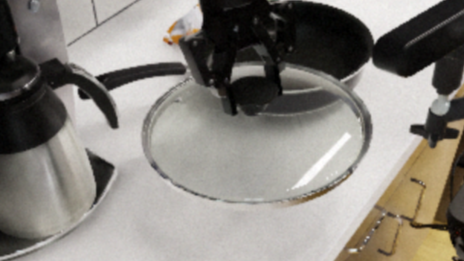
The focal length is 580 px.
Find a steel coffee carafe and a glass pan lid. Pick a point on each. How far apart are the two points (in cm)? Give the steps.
Steel coffee carafe: at (43, 164), depth ~ 67.6 cm
Glass pan lid: at (284, 167), depth ~ 63.4 cm
Difference in the image plane ~ 27.0 cm
Depth difference = 67.6 - 63.4 = 4.2 cm
Distance = sqrt(difference in the image plane**2 + depth difference**2) = sqrt(27.0**2 + 4.2**2) = 27.3 cm
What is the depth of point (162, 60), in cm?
103.6
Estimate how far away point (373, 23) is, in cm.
104.8
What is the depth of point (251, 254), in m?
0.70
